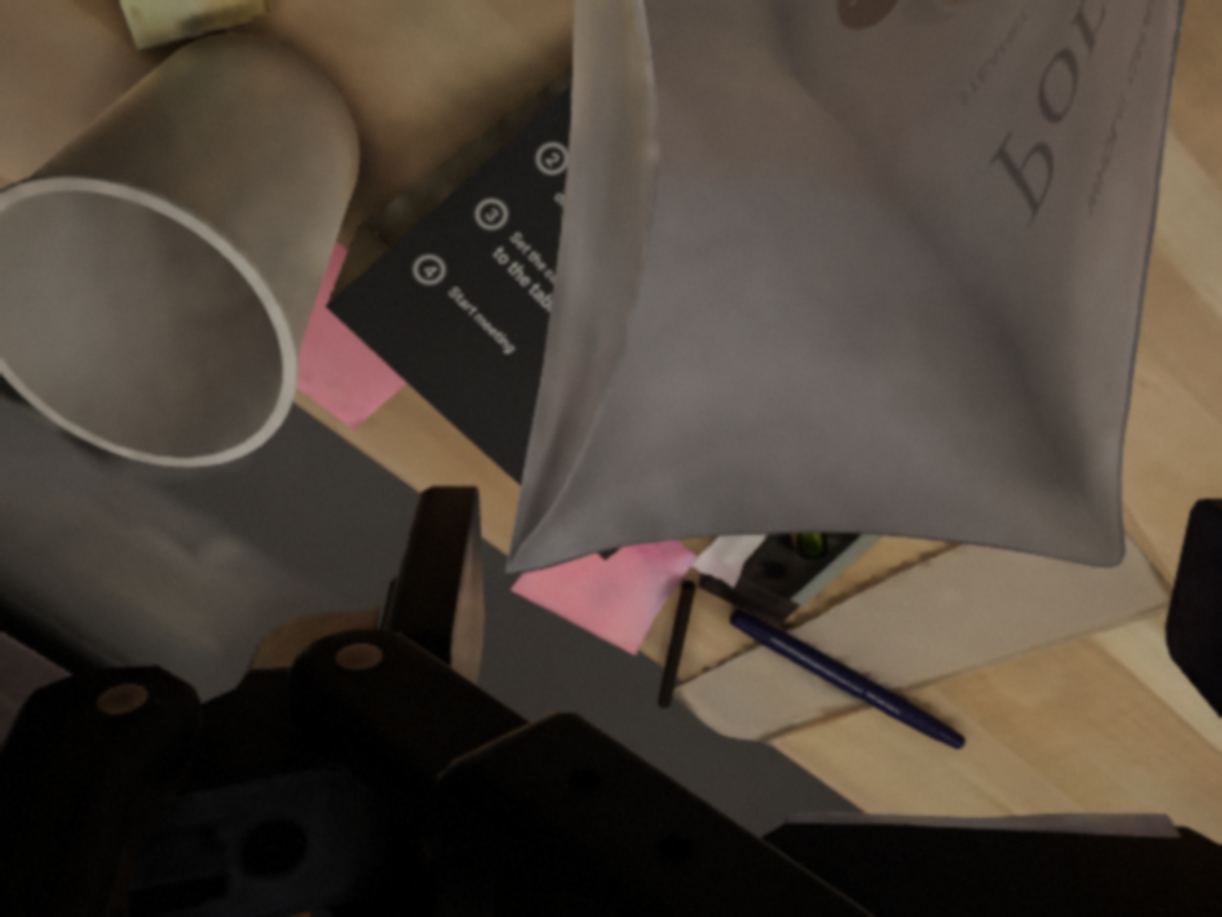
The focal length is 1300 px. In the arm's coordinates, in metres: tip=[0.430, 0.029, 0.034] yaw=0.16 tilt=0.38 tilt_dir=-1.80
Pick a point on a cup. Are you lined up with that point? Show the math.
Cup: pixel (155, 325)
Spot straight below the gripper: (818, 393)
Offset right in the image ~ -0.209 m
Offset up in the image ~ -0.155 m, after correcting for the viewing angle (in raw pixels, the point is above the landing spot)
Image right, in the arm's axes = (cos(yaw), sin(yaw)) = (cos(0.16), sin(0.16)) = (0.987, 0.159)
Image up, in the arm's axes = (-sin(yaw), cos(yaw)) = (-0.159, 0.987)
Move = offset right * image right + offset up * image up = -0.209 * (0.987, 0.159) + (-0.155) * (-0.159, 0.987) = (-0.182, -0.186) m
Target = tip + move = (0.430, 0.029) + (-0.182, -0.186) = (0.248, -0.157) m
Length of the move = sqrt((-0.182)**2 + (-0.186)**2) = 0.260 m
Lined up (within 0.02 m)? 0.260 >= 0.02, so no
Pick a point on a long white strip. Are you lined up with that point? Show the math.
Long white strip: pixel (736, 551)
Spot straight below the gripper: (818, 393)
Offset right in the image ~ -0.001 m
Offset up in the image ~ -0.279 m
Image right, in the arm's axes = (cos(yaw), sin(yaw)) = (cos(0.16), sin(0.16)) = (0.987, 0.159)
Image up, in the arm's axes = (-sin(yaw), cos(yaw)) = (-0.159, 0.987)
Move = offset right * image right + offset up * image up = -0.001 * (0.987, 0.159) + (-0.279) * (-0.159, 0.987) = (0.043, -0.276) m
Target = tip + move = (0.430, 0.029) + (0.043, -0.276) = (0.473, -0.247) m
Length of the move = sqrt(0.043**2 + (-0.276)**2) = 0.279 m
Lined up (within 0.02 m)? 0.279 >= 0.02, so no
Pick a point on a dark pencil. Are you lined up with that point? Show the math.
Dark pencil: pixel (686, 585)
Spot straight below the gripper: (818, 393)
Offset right in the image ~ -0.020 m
Offset up in the image ~ -0.327 m
Image right, in the arm's axes = (cos(yaw), sin(yaw)) = (cos(0.16), sin(0.16)) = (0.987, 0.159)
Image up, in the arm's axes = (-sin(yaw), cos(yaw)) = (-0.159, 0.987)
Move = offset right * image right + offset up * image up = -0.020 * (0.987, 0.159) + (-0.327) * (-0.159, 0.987) = (0.032, -0.326) m
Target = tip + move = (0.430, 0.029) + (0.032, -0.326) = (0.462, -0.297) m
Length of the move = sqrt(0.032**2 + (-0.326)**2) = 0.328 m
Lined up (within 0.02 m)? 0.328 >= 0.02, so no
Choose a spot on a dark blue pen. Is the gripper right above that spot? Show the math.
Dark blue pen: pixel (768, 635)
Spot straight below the gripper: (818, 393)
Offset right in the image ~ 0.019 m, after correcting for the viewing angle (in raw pixels, the point is left of the landing spot)
Offset up in the image ~ -0.345 m
Image right, in the arm's axes = (cos(yaw), sin(yaw)) = (cos(0.16), sin(0.16)) = (0.987, 0.159)
Image up, in the arm's axes = (-sin(yaw), cos(yaw)) = (-0.159, 0.987)
Move = offset right * image right + offset up * image up = 0.019 * (0.987, 0.159) + (-0.345) * (-0.159, 0.987) = (0.074, -0.337) m
Target = tip + move = (0.430, 0.029) + (0.074, -0.337) = (0.504, -0.308) m
Length of the move = sqrt(0.074**2 + (-0.337)**2) = 0.345 m
Lined up (within 0.02 m)? 0.345 >= 0.02, so no
